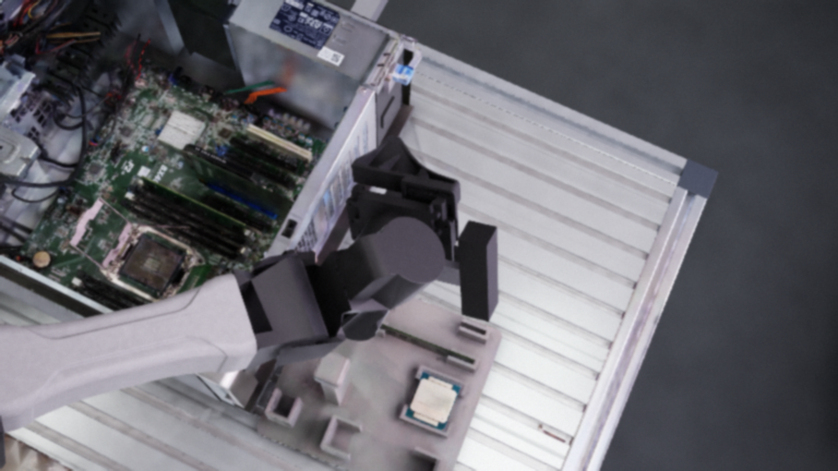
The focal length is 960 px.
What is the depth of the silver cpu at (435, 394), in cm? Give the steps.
Physical size ≈ 5.2 cm
Endpoints: (424, 422), (442, 379)
Size in pixels = √((442 - 424)² + (422 - 379)²) = 47 px
Depth = focal length × physical size / size in pixels = 960 × 5.2 / 47 = 106.2 cm
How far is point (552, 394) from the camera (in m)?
1.093
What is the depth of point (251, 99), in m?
1.125
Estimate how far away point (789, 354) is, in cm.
192.9
